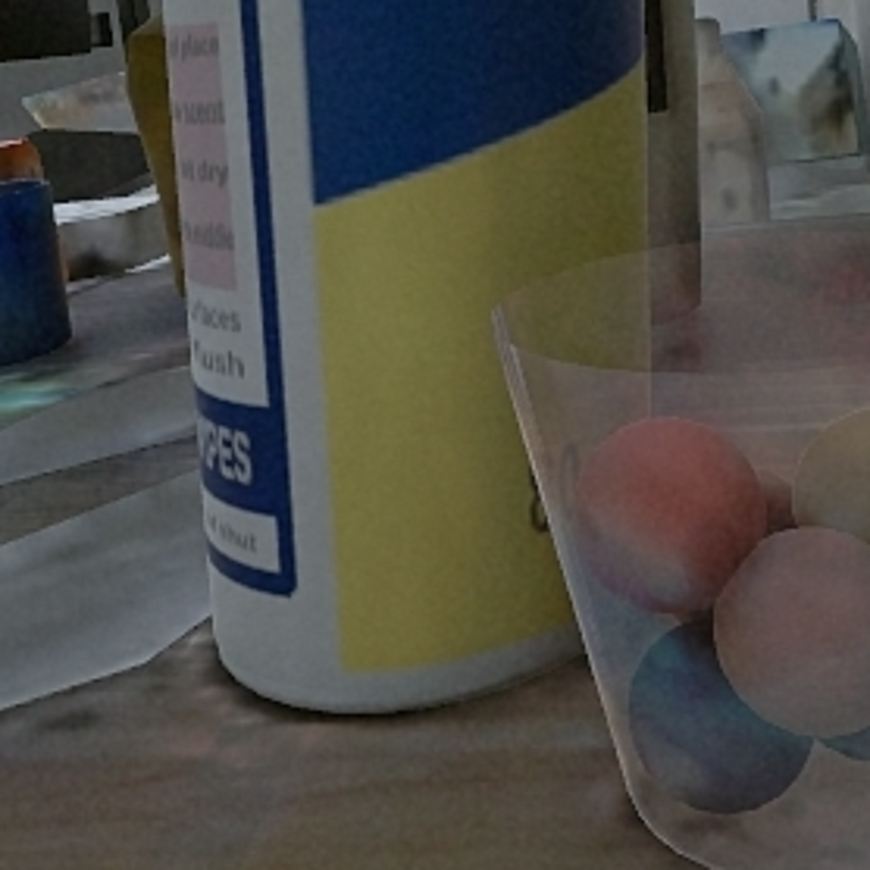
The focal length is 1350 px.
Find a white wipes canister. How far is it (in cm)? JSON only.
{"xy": [389, 514], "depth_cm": 26.5}
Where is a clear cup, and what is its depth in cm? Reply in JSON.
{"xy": [855, 386], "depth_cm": 17.6}
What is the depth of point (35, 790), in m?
0.260
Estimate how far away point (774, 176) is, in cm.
114.3
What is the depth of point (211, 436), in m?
0.284
